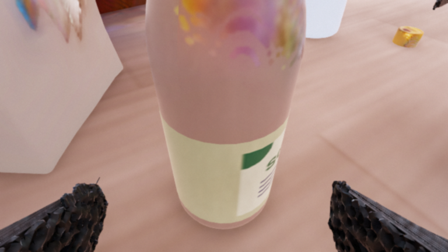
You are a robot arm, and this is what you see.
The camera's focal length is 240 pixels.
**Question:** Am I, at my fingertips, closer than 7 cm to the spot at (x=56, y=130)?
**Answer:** no

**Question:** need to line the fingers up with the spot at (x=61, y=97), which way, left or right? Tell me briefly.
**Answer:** Left!

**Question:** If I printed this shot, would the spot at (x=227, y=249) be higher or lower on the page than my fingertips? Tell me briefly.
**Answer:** In the shot, the spot at (x=227, y=249) appears lower than the fingertips.

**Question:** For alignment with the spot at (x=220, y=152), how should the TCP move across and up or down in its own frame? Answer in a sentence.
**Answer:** It's 0.2 cm right and 1.5 cm up in the gripper's frame.

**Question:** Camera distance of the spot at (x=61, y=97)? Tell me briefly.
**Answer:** Estimated at 19.0 cm.

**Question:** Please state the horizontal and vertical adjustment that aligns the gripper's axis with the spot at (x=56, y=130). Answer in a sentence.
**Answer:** The alignment correction needed for the spot at (x=56, y=130) in the end effector's frame is 12.5 cm left and 2.2 cm down.

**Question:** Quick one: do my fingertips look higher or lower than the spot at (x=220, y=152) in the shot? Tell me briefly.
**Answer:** The fingertips are lower in the shot.

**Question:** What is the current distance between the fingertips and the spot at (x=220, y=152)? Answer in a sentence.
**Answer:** I estimate 1.7 cm.

